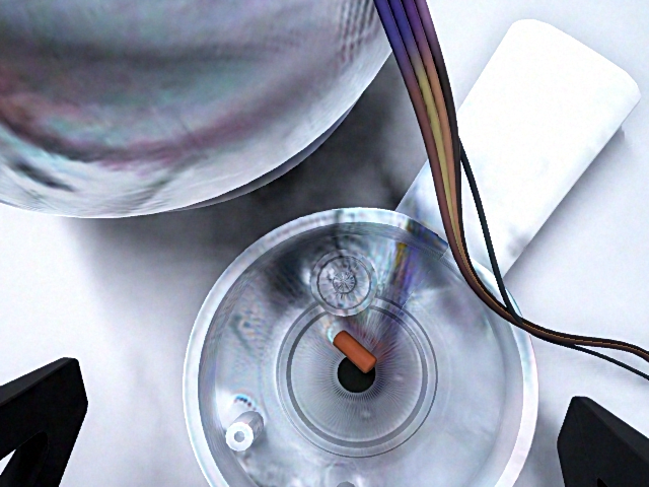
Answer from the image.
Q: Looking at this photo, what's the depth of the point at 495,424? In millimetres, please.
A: 128 mm
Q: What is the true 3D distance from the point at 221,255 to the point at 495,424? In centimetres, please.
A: 8.4 cm
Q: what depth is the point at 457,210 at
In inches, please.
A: 3.5 in
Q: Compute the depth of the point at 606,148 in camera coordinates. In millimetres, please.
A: 150 mm
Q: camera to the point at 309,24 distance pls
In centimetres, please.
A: 6.3 cm
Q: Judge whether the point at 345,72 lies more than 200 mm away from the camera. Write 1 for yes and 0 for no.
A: 0
